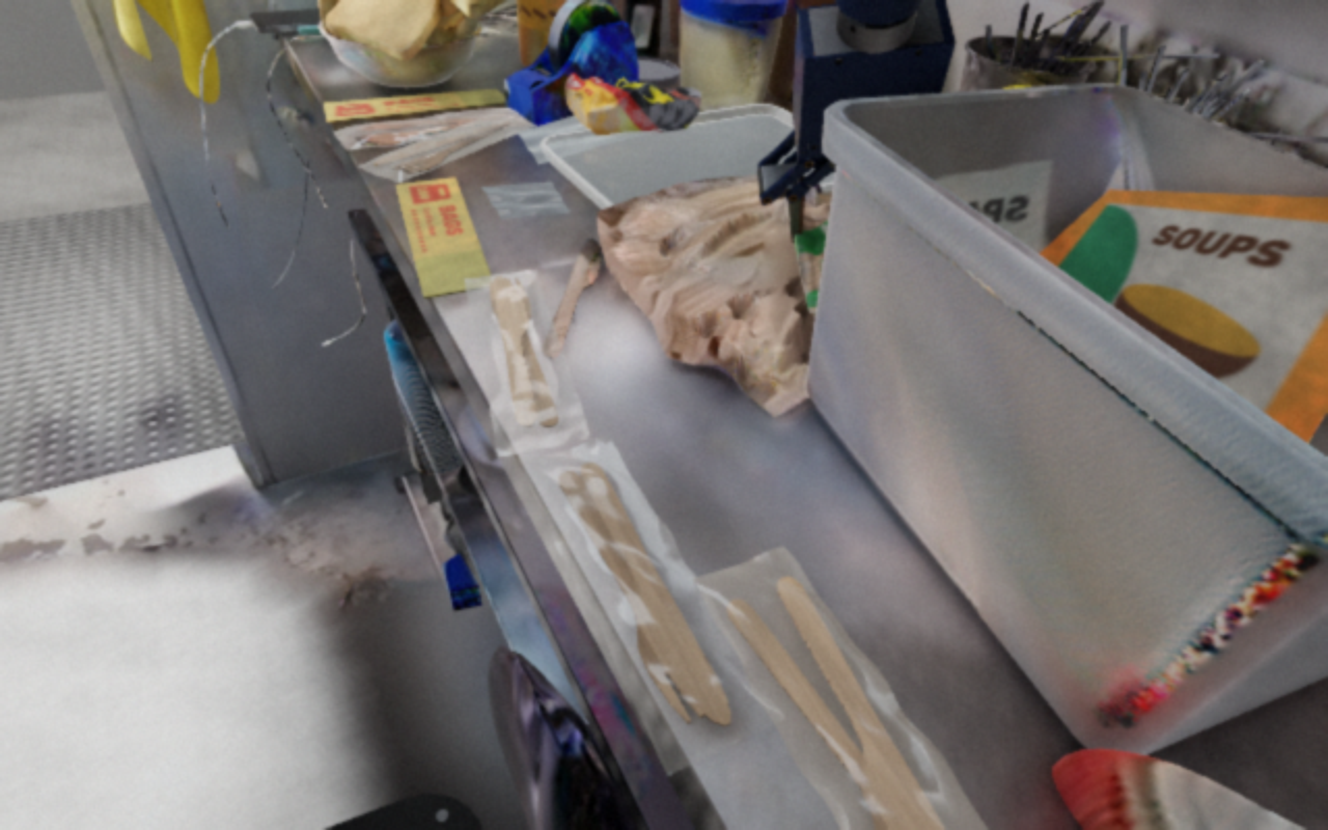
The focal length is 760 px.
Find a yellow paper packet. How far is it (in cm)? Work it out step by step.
Position in the image: (424, 210)
Edge pixels: (410, 243), (472, 228)
Size in the image = √((472 - 410)² + (243 - 228)²) = 64 px
Real size ≈ 5.2 cm
Distance = focal length × real size / size in the image = 760 × 5.2 / 64 = 61.8 cm
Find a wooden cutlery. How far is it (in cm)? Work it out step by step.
Position in the image: (353, 140)
Edge pixels: (338, 140), (520, 115)
Size in the image = √((520 - 338)² + (140 - 115)²) = 184 px
Real size ≈ 18.2 cm
Distance = focal length × real size / size in the image = 760 × 18.2 / 184 = 75.2 cm
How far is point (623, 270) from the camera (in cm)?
57.1
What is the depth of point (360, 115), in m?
0.789
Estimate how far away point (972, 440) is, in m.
0.340
